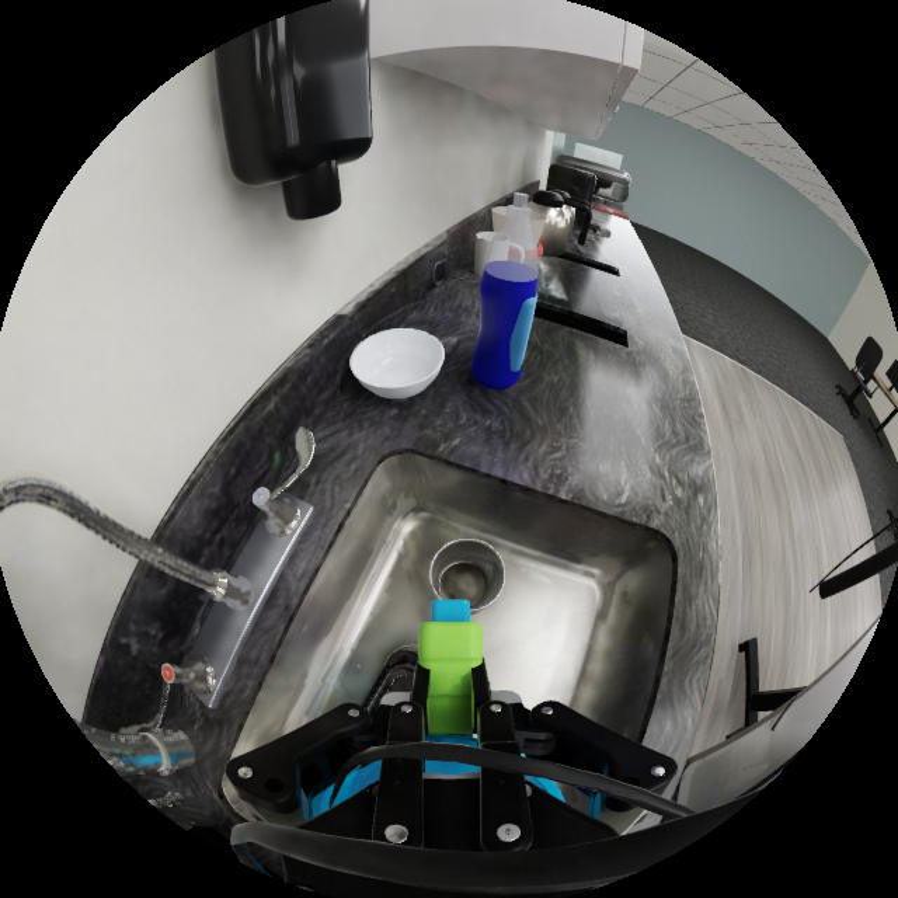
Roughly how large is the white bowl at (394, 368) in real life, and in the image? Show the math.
Actual size ≈ 12.8 cm
Edges: (349, 363), (443, 363)
Apparent size = 443 - 349 = 94 px
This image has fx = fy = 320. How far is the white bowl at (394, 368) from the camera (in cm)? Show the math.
Depth = focal length · actual size / apparent size = 320 · 12.8 / 94 = 43.6 cm
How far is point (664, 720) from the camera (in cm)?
19.7
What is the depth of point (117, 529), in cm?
11.8
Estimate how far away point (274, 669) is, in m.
0.25
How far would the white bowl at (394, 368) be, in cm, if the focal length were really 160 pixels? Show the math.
Depth = focal length · actual size / apparent size = 160 · 12.8 / 94 = 21.8 cm
